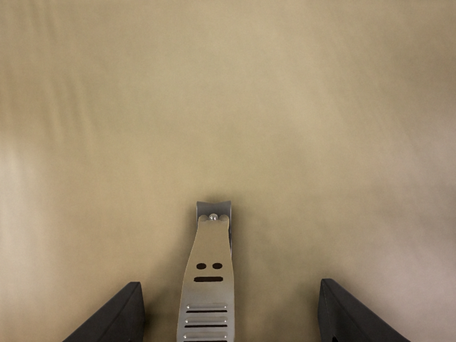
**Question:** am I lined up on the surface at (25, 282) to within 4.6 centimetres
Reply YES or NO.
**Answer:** NO

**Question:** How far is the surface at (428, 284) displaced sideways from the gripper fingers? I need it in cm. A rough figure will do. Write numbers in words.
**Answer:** Right: six centimetres

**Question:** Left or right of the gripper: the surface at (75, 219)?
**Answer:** Left

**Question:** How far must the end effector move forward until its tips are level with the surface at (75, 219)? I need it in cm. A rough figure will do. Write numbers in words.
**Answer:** Two centimetres

